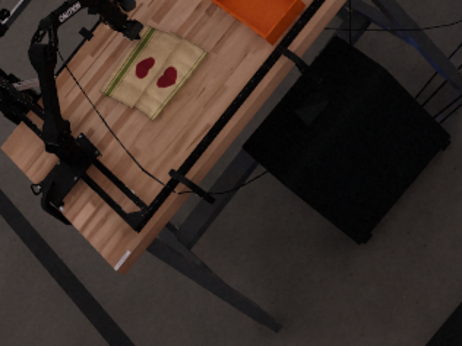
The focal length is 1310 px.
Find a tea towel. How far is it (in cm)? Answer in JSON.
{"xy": [146, 69], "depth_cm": 405.0}
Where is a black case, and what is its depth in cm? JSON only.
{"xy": [386, 137], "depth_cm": 410.4}
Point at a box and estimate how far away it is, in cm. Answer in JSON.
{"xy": [269, 21], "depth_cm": 385.3}
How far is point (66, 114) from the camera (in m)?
4.190
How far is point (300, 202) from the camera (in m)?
4.539
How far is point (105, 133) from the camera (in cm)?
403.9
